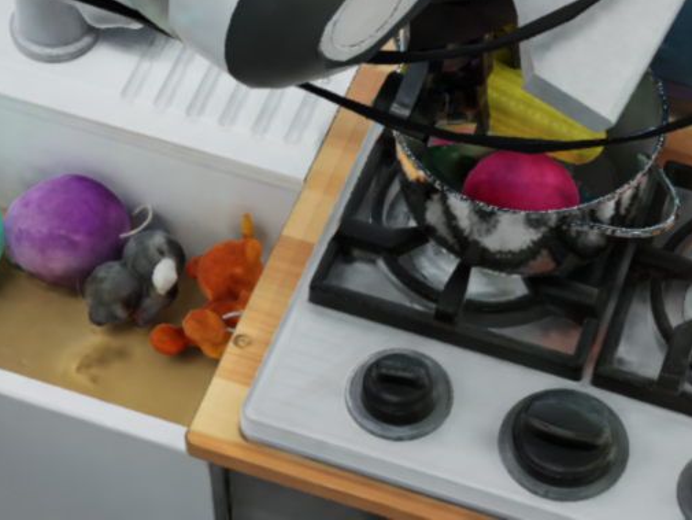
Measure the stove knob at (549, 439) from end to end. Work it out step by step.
Actual span ≈ 4.9 cm
Endpoints: (511, 439), (618, 439)
Span in the image = 618 − 511 = 107 px
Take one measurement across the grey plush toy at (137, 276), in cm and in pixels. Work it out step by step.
Actual span ≈ 6.3 cm
Endpoints: (98, 326), (171, 235)
Span in the image = √((171 − 98)² + (326 − 235)²) = 117 px
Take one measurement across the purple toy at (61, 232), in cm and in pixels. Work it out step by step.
Actual span ≈ 6.5 cm
Endpoints: (14, 260), (119, 200)
Span in the image = √((119 − 14)² + (260 − 200)²) = 121 px
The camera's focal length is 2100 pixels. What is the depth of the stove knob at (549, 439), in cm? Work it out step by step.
Depth = focal length × actual span / span in the image = 2100 × 4.9 / 107 = 96.2 cm
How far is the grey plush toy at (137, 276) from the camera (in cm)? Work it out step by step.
Depth = focal length × actual span / span in the image = 2100 × 6.3 / 117 = 113.1 cm
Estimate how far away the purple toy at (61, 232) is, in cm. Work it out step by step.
Depth = focal length × actual span / span in the image = 2100 × 6.5 / 121 = 112.8 cm
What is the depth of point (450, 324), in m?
0.99
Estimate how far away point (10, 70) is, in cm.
111.8
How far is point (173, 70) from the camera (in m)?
1.12
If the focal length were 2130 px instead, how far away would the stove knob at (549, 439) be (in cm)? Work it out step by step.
Depth = focal length × actual span / span in the image = 2130 × 4.9 / 107 = 97.5 cm
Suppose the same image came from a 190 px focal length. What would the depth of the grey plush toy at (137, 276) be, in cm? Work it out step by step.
Depth = focal length × actual span / span in the image = 190 × 6.3 / 117 = 10.2 cm
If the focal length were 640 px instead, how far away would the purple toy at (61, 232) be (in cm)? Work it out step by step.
Depth = focal length × actual span / span in the image = 640 × 6.5 / 121 = 34.4 cm
